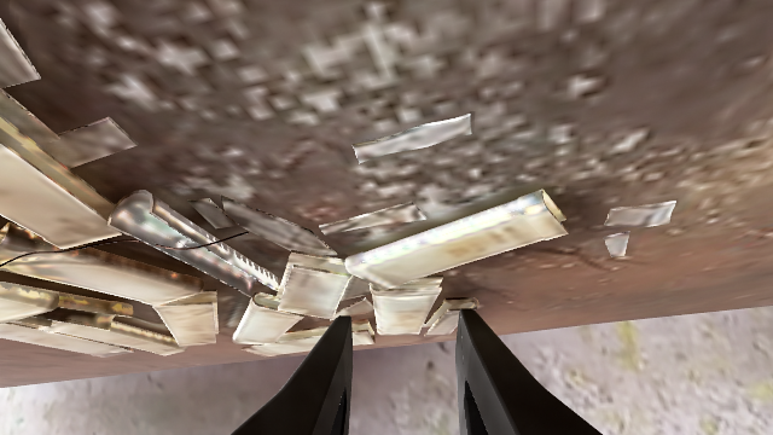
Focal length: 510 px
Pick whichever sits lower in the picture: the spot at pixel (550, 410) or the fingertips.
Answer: the spot at pixel (550, 410)
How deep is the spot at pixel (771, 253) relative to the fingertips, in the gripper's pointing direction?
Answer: 0.7 cm
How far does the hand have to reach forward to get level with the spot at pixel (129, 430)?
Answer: 8.3 cm
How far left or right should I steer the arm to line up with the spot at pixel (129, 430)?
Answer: 13.9 cm to the left
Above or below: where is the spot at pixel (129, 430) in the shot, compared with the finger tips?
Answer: below
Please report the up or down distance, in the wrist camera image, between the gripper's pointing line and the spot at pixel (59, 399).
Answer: 15.4 cm down
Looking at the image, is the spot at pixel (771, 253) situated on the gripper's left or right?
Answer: right
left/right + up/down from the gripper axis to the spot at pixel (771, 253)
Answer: 7.7 cm to the right, 1.9 cm up
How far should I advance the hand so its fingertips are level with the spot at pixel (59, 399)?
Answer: 10.3 cm
